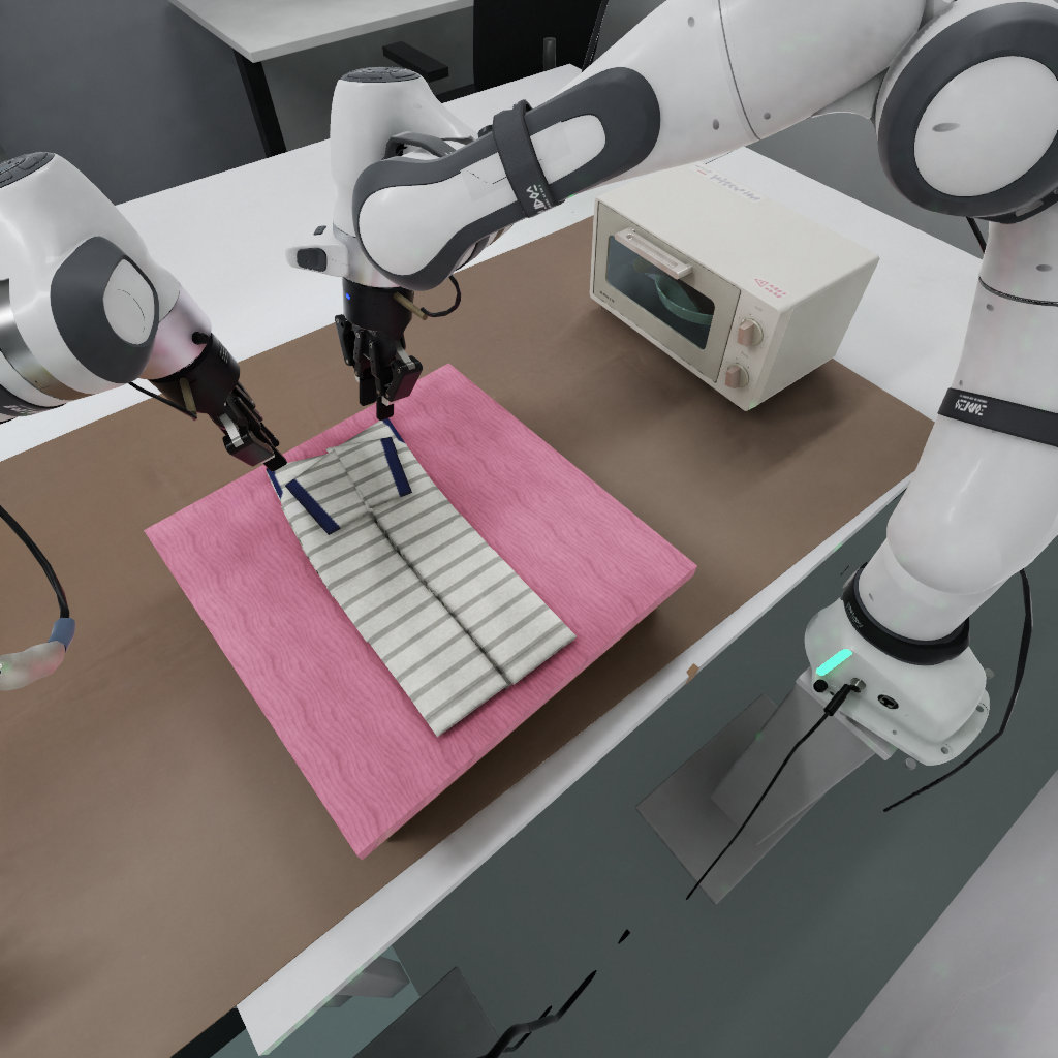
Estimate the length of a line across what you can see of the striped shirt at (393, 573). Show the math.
Real size ≈ 16.6 cm
Opposite edges: (344, 611), (465, 519)
Apparent size = sqrt((465 - 344)^2 + (611 - 519)^2) = 152 px
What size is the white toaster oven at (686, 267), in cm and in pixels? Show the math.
Real size ≈ 41.5 cm
Opposite edges: (594, 219), (838, 347)
Apparent size = sqrt((838 - 594)^2 + (347 - 219)^2) = 276 px
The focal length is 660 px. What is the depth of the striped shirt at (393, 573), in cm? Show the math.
Depth = focal length * real size / apparent size = 660 * 16.6 / 152 = 72.1 cm
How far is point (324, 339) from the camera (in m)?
1.094
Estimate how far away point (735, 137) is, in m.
0.466
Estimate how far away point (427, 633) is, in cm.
66.0
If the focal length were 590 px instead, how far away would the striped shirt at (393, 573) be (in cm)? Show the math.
Depth = focal length * real size / apparent size = 590 * 16.6 / 152 = 64.4 cm
